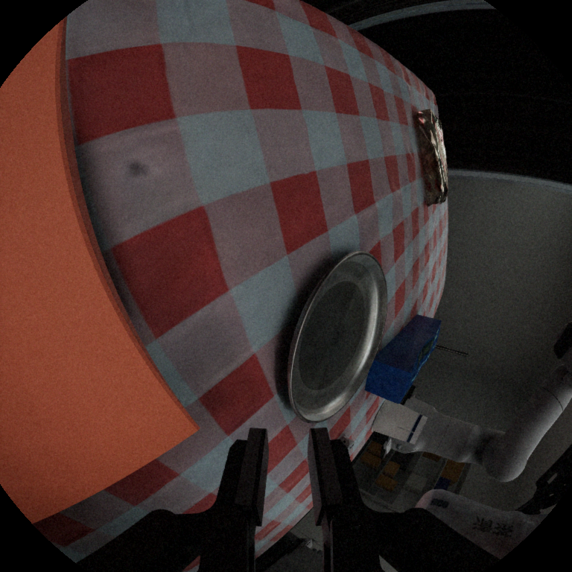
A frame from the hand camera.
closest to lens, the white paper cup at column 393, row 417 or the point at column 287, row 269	the point at column 287, row 269
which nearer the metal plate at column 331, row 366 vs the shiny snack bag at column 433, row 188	the metal plate
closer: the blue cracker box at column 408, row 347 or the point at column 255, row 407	the point at column 255, row 407
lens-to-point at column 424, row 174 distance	12.0 inches
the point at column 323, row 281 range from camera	5.3 inches
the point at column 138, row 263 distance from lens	3.0 inches
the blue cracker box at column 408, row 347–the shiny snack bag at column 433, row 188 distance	9.7 inches
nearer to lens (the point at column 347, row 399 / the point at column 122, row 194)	the point at column 122, row 194
